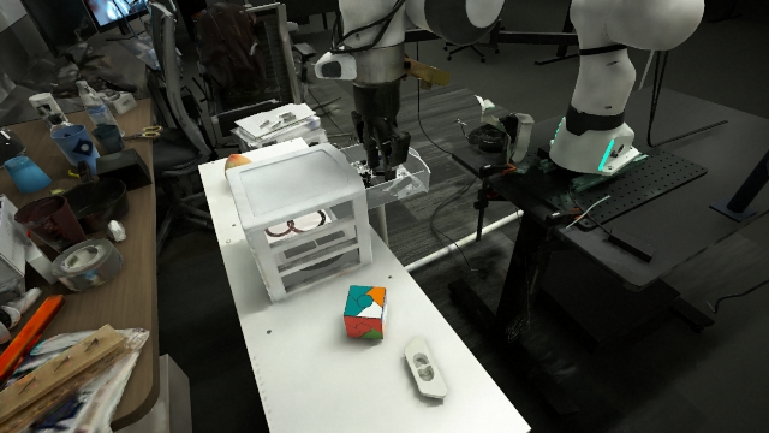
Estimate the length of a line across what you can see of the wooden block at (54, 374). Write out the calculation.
Real span ~ 6.4 cm
Opposite edges: (46, 363), (69, 395)
Span in the image = sqrt((69 - 46)**2 + (395 - 363)**2) = 39 px
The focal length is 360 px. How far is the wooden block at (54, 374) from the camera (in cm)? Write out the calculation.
Depth = focal length * real span / span in the image = 360 * 6.4 / 39 = 59.1 cm
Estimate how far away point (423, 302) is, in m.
0.610
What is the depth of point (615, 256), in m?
0.736
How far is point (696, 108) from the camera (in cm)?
123.0
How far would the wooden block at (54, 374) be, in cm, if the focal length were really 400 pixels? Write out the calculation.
Depth = focal length * real span / span in the image = 400 * 6.4 / 39 = 65.6 cm
